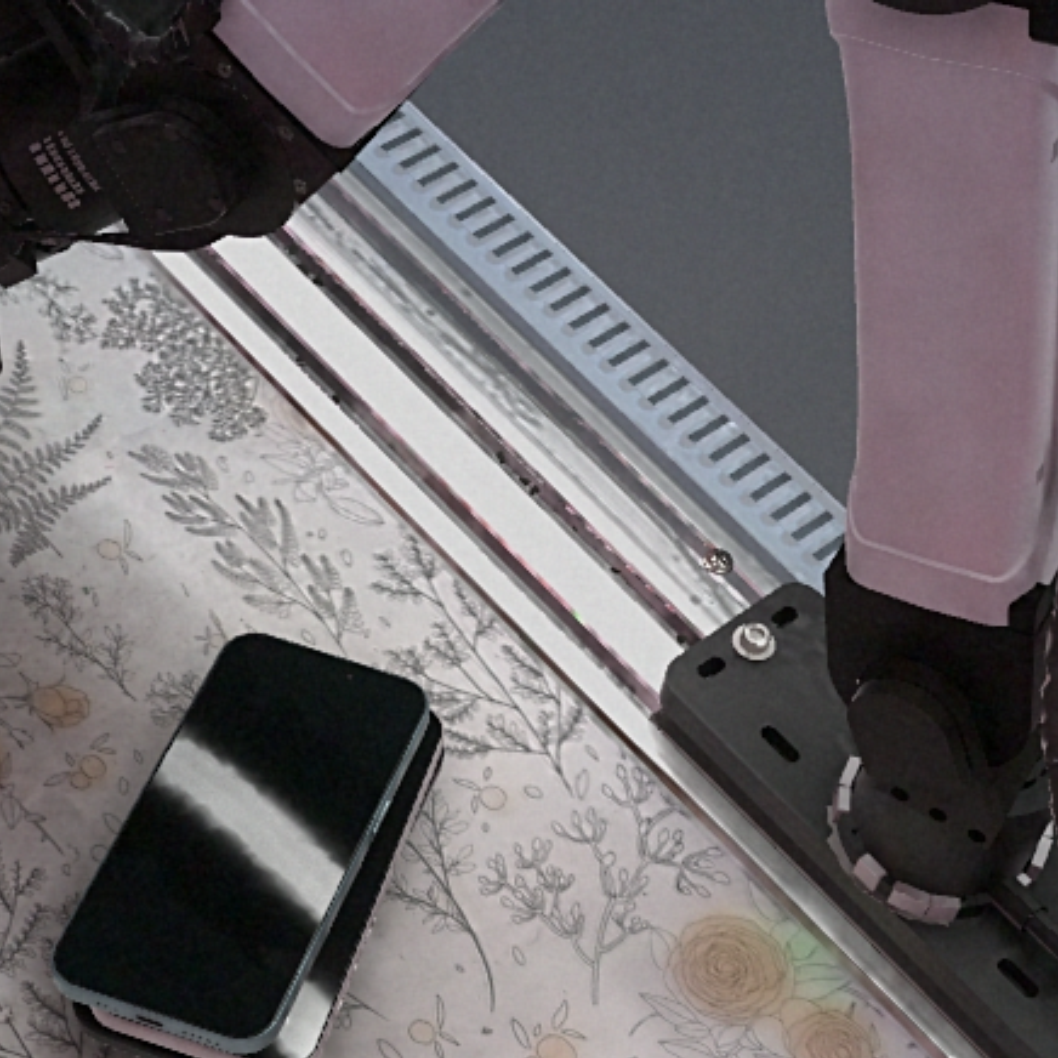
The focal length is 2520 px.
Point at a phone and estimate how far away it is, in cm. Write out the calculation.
Pixel: (239, 797)
Edges: (141, 791), (346, 890)
Size in the image = sqrt((346 - 141)^2 + (890 - 791)^2) = 228 px
Real size ≈ 7.3 cm
Depth = focal length * real size / size in the image = 2520 * 7.3 / 228 = 80.7 cm
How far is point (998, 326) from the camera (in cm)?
61.3
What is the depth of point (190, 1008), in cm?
73.3
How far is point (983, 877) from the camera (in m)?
0.786
